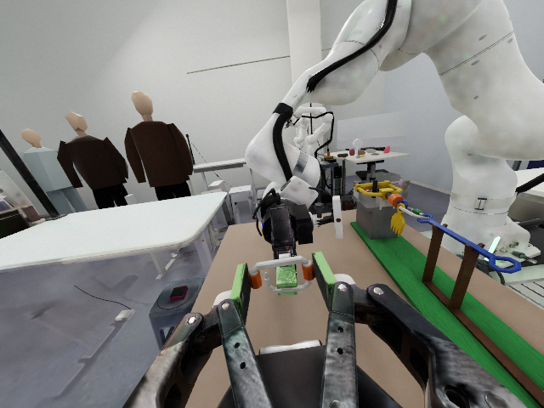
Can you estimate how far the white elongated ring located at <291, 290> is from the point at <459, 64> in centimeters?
57.3 centimetres.
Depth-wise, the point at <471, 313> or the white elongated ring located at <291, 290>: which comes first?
The white elongated ring located at <291, 290>.
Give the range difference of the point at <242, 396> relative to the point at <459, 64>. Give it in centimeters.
-30.8 centimetres.
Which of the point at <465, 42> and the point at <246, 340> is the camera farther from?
The point at <465, 42>.
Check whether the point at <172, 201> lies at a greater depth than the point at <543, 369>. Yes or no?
Yes.
